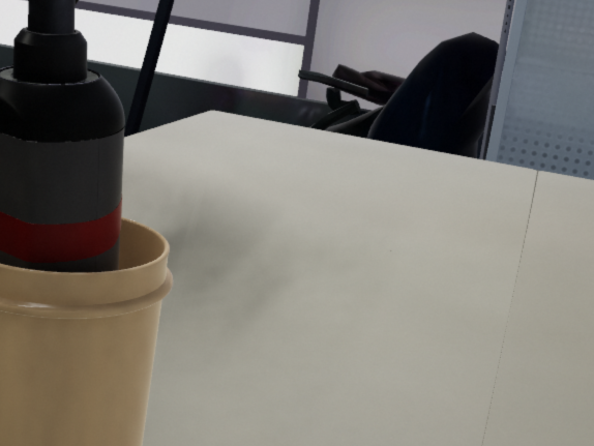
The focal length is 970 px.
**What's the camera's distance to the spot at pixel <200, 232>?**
Somewhere near 683 millimetres.

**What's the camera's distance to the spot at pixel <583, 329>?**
Somewhere near 598 millimetres.

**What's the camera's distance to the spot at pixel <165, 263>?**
Somewhere near 243 millimetres.

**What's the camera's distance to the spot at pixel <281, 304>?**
Somewhere near 565 millimetres.

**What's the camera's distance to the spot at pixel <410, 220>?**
Somewhere near 798 millimetres.

